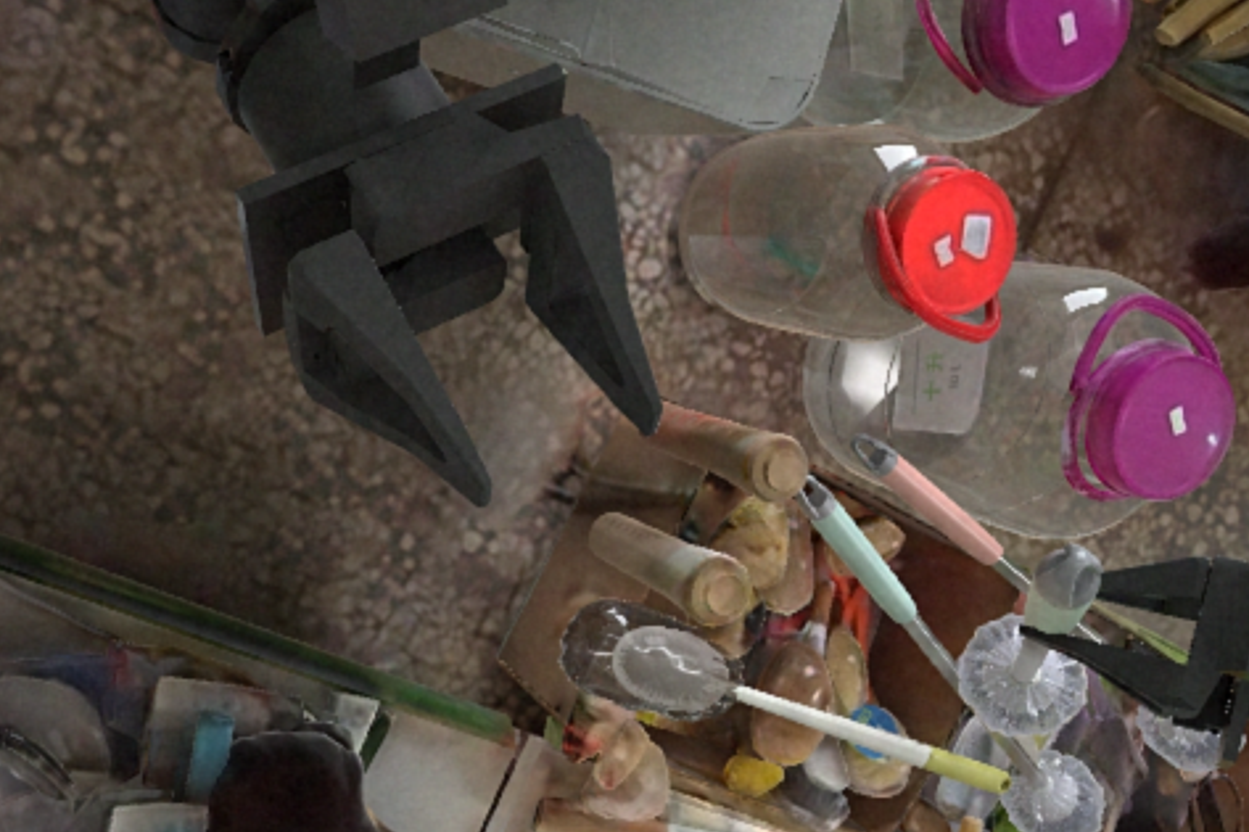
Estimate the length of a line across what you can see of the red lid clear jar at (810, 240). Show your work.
Actual span ≈ 17.2 cm
Endpoints: (786, 330), (841, 127)
Span in the image = sqrt((841 - 786)^2 + (330 - 127)^2) = 210 px
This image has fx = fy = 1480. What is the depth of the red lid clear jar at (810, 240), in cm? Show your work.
Distance from the camera = focal length * actual span / span in the image = 1480 * 17.2 / 210 = 121.2 cm
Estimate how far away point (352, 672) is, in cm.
117.3
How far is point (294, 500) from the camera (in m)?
1.288
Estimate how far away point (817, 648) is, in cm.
131.8
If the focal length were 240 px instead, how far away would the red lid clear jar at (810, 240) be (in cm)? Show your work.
Distance from the camera = focal length * actual span / span in the image = 240 * 17.2 / 210 = 19.7 cm
